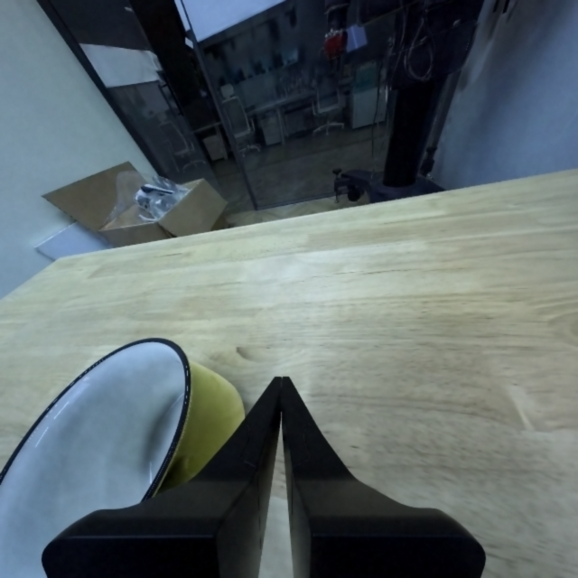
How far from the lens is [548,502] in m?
0.093

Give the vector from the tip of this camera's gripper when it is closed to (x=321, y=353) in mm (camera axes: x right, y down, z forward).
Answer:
(36, 7, 68)

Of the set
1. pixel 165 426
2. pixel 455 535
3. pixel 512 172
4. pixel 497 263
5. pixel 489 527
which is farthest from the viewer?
pixel 512 172

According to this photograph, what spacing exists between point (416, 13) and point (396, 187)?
0.650m

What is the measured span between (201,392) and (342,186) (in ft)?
6.177

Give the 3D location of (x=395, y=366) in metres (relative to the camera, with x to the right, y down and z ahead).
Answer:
(0.091, 0.066, 0.149)

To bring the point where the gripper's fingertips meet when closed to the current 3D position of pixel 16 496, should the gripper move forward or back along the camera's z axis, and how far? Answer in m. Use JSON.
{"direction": "back", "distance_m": 0.020}

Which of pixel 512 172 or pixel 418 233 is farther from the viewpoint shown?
pixel 512 172

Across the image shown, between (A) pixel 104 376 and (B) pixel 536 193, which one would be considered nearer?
(A) pixel 104 376

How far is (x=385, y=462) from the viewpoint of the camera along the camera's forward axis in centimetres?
11.5

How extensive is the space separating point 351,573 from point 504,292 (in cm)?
24.4

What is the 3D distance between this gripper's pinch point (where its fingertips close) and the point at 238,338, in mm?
115

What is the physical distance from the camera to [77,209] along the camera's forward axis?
1.190 metres

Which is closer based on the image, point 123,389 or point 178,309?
point 123,389

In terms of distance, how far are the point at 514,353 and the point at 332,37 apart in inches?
55.10

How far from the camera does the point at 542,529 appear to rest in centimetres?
8.9

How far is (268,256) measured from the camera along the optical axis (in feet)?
0.957

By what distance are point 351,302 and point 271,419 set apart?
156mm

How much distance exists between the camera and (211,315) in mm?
235

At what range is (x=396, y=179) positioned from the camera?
1117 mm

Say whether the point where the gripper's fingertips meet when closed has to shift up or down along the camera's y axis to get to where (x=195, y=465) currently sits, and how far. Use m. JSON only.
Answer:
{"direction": "down", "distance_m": 0.036}

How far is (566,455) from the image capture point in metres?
0.101

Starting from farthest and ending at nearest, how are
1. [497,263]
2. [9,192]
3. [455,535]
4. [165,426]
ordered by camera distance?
[9,192] > [497,263] > [165,426] > [455,535]

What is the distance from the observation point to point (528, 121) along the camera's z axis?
794 millimetres

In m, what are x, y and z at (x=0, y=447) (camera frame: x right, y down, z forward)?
(-0.305, 0.168, 0.184)

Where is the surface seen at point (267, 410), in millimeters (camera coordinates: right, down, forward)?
(-9, 50, 72)

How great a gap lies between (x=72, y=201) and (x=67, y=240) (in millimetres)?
263
